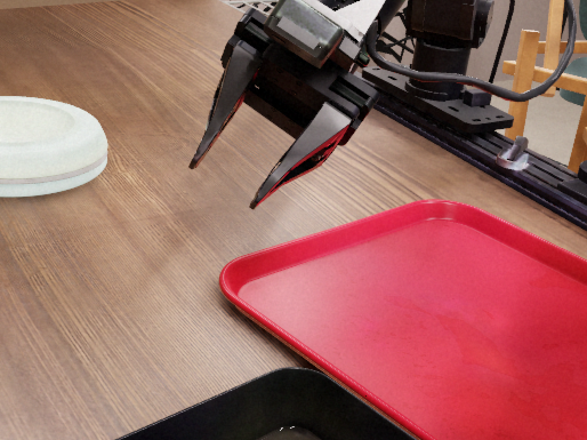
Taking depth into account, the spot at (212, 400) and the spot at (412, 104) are 65.8 centimetres apart.
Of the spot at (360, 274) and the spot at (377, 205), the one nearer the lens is the spot at (360, 274).
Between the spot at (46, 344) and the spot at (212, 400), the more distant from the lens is the spot at (46, 344).
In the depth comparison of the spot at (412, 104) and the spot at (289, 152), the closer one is the spot at (289, 152).
